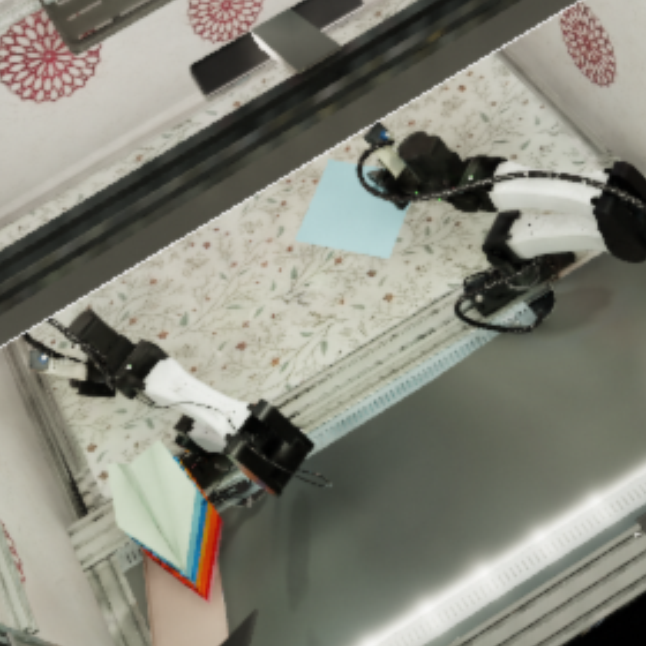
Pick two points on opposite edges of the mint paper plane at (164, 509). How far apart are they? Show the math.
Real size ≈ 12.4 cm
Opposite edges: (122, 529), (193, 497)
Size in the image = √((193 - 122)² + (529 - 497)²) = 78 px
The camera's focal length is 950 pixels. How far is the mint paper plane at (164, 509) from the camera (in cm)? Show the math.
Distance from the camera = focal length · real size / size in the image = 950 · 12.4 / 78 = 151.0 cm
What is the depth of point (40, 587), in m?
1.425
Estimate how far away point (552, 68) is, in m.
1.898
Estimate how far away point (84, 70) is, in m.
1.905
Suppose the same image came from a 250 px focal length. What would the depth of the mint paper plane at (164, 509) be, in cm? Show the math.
Distance from the camera = focal length · real size / size in the image = 250 · 12.4 / 78 = 39.7 cm
